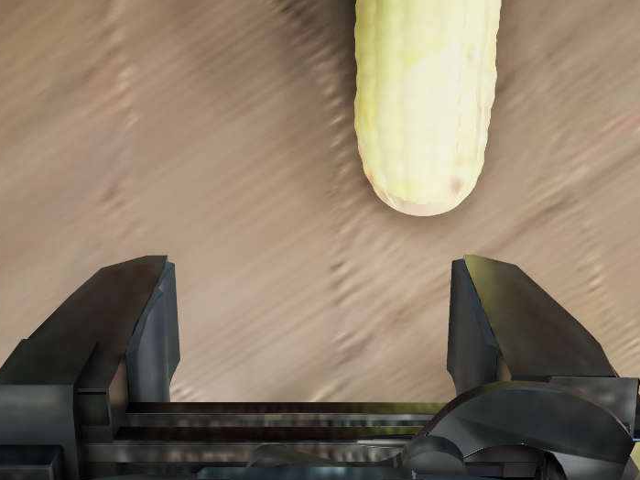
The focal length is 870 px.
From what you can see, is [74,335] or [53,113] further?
[53,113]

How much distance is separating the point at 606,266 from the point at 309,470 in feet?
0.503

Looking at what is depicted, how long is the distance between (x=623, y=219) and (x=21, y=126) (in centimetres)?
16.1

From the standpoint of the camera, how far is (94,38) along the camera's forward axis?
22.3 centimetres

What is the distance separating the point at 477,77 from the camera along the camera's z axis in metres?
0.196

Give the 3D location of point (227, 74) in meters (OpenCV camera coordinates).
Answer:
(-0.024, -0.043, 0.224)

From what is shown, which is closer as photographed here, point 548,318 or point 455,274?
point 548,318

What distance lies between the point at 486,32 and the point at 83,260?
120 mm

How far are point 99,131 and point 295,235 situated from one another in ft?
0.191

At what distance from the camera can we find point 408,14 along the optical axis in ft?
0.623

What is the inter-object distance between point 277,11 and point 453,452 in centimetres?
14.6

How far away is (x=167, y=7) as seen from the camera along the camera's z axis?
221 mm

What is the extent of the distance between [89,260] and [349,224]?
70 millimetres

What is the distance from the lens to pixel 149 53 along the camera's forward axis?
224 millimetres

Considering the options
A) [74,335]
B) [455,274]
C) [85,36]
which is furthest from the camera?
[85,36]

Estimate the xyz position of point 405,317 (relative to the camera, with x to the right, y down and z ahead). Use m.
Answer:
(0.023, 0.021, 0.236)

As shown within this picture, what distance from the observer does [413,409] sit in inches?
4.94

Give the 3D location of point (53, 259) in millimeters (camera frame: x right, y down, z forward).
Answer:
(-71, 5, 234)

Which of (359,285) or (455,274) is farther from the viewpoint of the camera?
(359,285)

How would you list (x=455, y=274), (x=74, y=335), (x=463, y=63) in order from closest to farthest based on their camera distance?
(x=74, y=335) < (x=455, y=274) < (x=463, y=63)

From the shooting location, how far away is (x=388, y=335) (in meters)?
0.237

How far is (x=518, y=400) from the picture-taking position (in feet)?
0.348

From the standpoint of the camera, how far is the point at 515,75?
0.224m
